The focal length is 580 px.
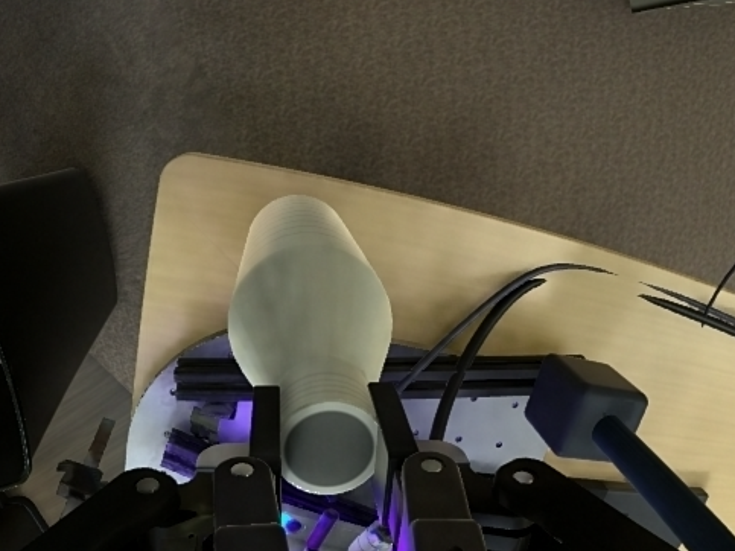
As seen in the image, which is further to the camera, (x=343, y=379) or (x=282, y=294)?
(x=282, y=294)

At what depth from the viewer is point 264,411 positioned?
135 mm

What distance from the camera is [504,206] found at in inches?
47.88

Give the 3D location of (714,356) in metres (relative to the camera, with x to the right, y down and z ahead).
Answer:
(0.359, 0.073, 0.519)

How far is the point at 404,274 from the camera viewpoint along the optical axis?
1.454 feet

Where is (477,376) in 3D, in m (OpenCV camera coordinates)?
(0.085, 0.076, 0.434)

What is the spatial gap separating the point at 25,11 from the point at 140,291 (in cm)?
64.9

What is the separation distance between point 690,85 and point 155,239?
131.4 centimetres

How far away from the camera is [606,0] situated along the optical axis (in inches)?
44.47

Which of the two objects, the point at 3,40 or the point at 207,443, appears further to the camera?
the point at 3,40

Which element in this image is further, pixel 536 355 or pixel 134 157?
pixel 134 157

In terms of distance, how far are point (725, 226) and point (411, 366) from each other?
1283 millimetres

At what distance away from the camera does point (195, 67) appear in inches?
41.01

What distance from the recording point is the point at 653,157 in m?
1.243

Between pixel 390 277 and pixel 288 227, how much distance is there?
7.83 inches

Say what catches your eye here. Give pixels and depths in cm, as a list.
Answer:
- whitish bottle (302, 296): 18.2 cm
- thin cable (426, 358): 42.6 cm

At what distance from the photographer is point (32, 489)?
1.224m

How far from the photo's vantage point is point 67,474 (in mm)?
503
